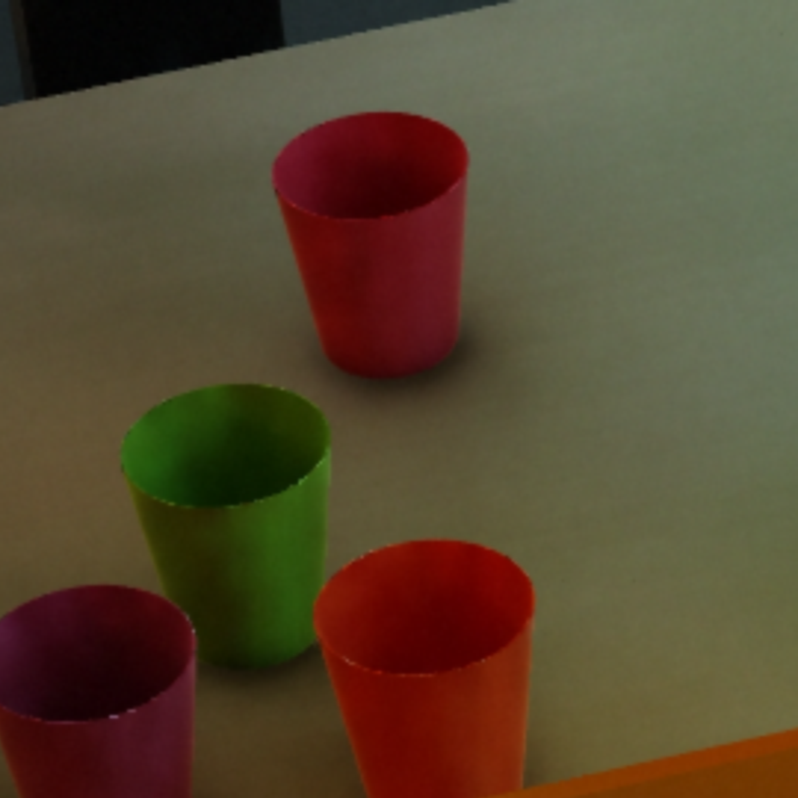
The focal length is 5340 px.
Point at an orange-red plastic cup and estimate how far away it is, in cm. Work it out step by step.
Location: (415, 737)
Edge pixels: (334, 694), (531, 650)
Size in the image = √((531 - 334)² + (694 - 650)²) = 202 px
Real size ≈ 6.9 cm
Depth = focal length × real size / size in the image = 5340 × 6.9 / 202 = 182.4 cm
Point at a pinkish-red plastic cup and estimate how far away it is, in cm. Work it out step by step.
Location: (341, 220)
Edge pixels: (370, 112), (370, 377)
Size in the image = 377 - 112 = 265 px
Real size ≈ 10.3 cm
Depth = focal length × real size / size in the image = 5340 × 10.3 / 265 = 207.6 cm
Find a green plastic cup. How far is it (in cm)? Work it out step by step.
Location: (246, 565)
Edge pixels: (224, 384), (224, 667)
Size in the image = 667 - 384 = 283 px
Real size ≈ 10.2 cm
Depth = focal length × real size / size in the image = 5340 × 10.2 / 283 = 192.5 cm
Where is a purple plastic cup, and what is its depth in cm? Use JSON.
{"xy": [131, 746], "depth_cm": 179.4}
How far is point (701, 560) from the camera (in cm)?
195.8
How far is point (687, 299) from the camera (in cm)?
209.4
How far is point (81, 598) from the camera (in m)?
1.844
